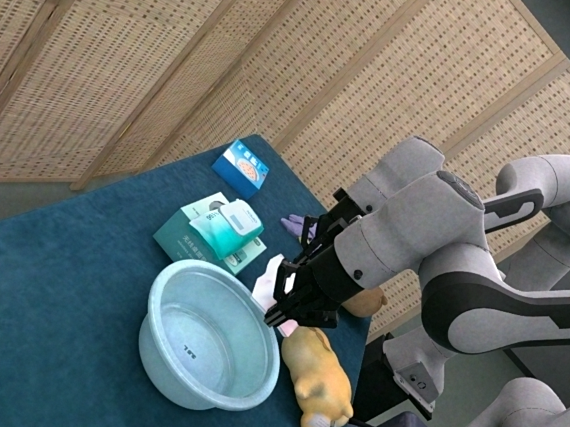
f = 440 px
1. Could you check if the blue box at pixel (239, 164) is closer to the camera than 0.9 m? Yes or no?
no
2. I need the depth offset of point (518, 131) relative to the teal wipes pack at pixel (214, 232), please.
about 0.93 m
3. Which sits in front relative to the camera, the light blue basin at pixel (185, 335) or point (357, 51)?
the light blue basin at pixel (185, 335)
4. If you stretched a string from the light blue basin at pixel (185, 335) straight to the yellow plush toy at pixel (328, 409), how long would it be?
about 0.30 m
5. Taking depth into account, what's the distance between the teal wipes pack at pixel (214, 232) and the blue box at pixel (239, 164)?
about 0.46 m
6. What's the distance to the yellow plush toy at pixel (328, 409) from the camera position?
about 0.82 m
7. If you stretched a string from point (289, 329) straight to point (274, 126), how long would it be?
about 1.42 m
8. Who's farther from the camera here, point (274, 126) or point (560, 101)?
point (274, 126)
